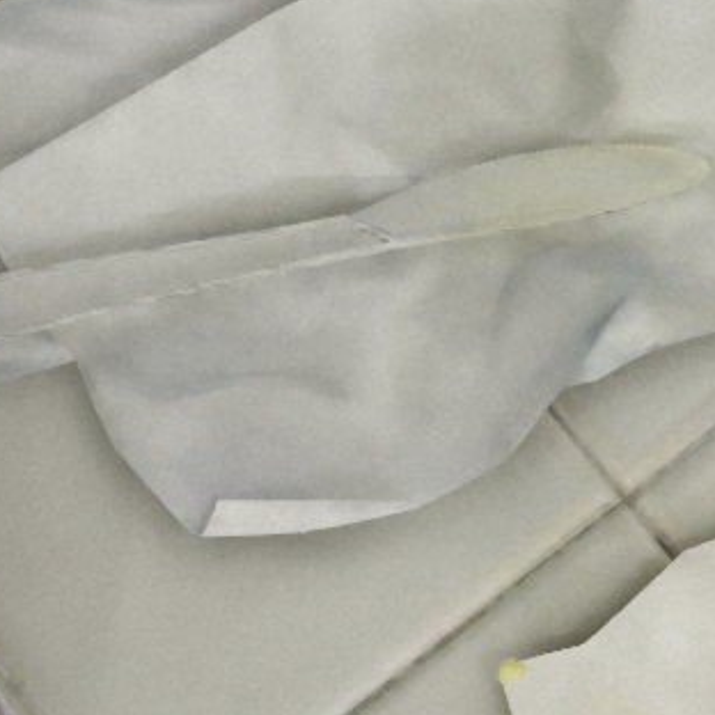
camera depth of point (354, 599)	1.109 metres
point (74, 44) depth value	1.128 metres
point (191, 207) z distance from camera	1.123 metres
spatial distance point (354, 599) to point (191, 207)	0.081 metres
point (640, 521) / point (74, 44) distance	0.141 metres
sensor-to-point (8, 530) distance	1.113 metres
